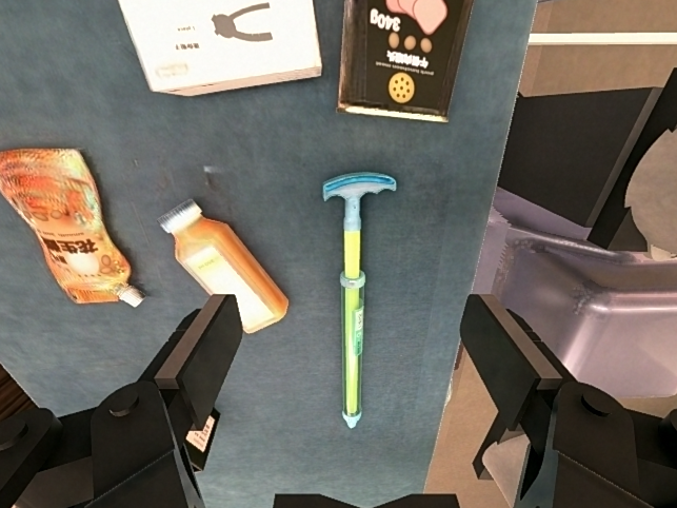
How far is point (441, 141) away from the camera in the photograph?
0.272 metres

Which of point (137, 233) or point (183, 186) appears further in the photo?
point (137, 233)

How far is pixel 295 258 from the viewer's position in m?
0.334

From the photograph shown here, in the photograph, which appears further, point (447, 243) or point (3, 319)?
point (3, 319)

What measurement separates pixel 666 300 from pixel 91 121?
67.3 cm

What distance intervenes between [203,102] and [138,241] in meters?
0.182

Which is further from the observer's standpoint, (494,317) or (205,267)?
(205,267)

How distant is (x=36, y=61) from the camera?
0.243 m

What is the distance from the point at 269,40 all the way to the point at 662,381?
64.4 cm

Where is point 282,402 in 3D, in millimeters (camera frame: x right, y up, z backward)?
(-95, -250, -462)

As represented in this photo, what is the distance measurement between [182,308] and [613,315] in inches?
21.72

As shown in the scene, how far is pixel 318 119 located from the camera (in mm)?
263

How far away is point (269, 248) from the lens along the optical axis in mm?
328

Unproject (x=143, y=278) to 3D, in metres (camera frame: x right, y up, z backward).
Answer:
(-0.248, -0.031, -0.348)

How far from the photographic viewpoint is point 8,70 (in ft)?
0.807

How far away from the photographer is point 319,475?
575mm

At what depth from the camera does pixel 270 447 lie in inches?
20.71

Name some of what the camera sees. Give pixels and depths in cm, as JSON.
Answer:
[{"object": "white box", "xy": [183, 10], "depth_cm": 18.4}, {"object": "orange spout pouch", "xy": [66, 249], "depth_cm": 30.4}, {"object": "orange bottle", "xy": [197, 253], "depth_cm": 28.5}]
